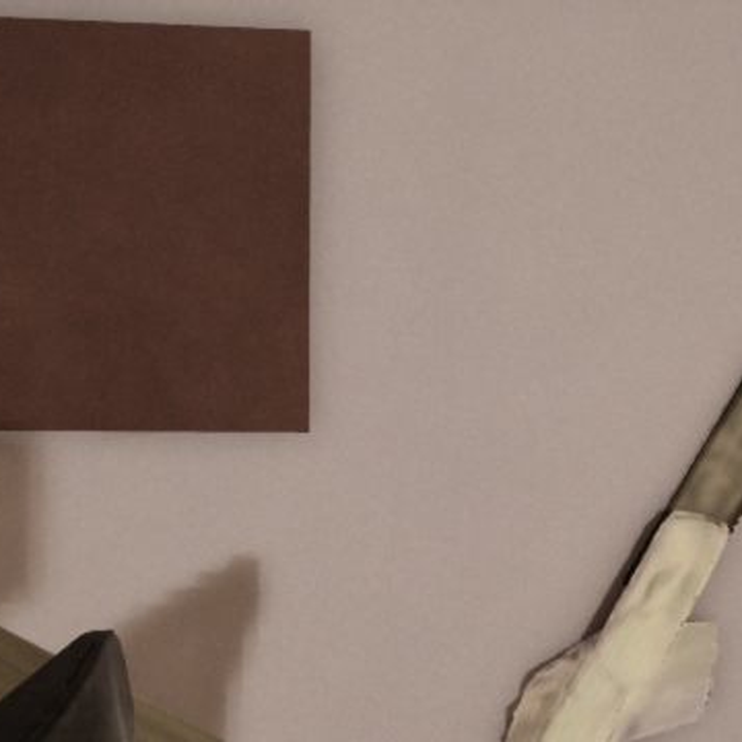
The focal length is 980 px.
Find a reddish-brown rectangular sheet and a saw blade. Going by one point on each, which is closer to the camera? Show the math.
Reddish-brown rectangular sheet: at (21, 262), depth ≈ 23.4 cm
Saw blade: at (642, 654), depth ≈ 28.0 cm
Depths: 23.4 < 28.0
Closer to the camera: reddish-brown rectangular sheet
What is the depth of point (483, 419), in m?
0.26
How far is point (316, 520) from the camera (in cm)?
26.8
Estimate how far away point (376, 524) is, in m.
0.27
